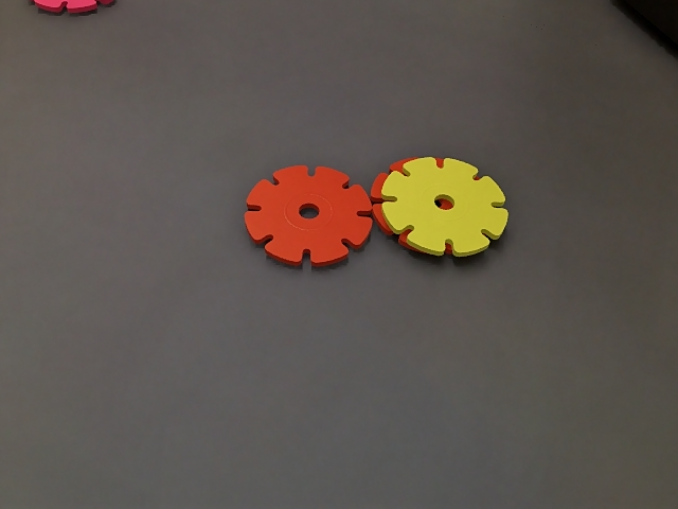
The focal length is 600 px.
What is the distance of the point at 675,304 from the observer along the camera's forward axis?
0.489 ft

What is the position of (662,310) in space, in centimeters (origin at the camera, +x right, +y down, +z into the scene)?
(7.9, 1.4, 14.8)

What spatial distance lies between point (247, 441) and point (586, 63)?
17.0cm

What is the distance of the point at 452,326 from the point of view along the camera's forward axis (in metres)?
0.142

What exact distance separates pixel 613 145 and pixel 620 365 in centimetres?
7.6

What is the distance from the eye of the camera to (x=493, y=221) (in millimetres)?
155

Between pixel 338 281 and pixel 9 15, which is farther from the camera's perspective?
pixel 9 15

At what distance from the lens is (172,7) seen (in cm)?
21.3

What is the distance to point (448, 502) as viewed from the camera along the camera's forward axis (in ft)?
0.386

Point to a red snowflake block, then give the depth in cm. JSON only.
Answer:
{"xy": [304, 193], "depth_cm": 16.0}

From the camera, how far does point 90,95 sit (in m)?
0.183

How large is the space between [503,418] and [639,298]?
5.1cm

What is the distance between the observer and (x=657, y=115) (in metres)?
0.193

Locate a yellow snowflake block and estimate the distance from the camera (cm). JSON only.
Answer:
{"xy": [460, 176], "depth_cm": 16.4}

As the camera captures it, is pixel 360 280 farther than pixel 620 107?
No

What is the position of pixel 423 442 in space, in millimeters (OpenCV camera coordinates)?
(17, 39, 124)

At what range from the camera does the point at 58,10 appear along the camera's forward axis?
0.206 metres

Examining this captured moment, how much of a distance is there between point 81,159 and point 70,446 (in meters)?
0.082
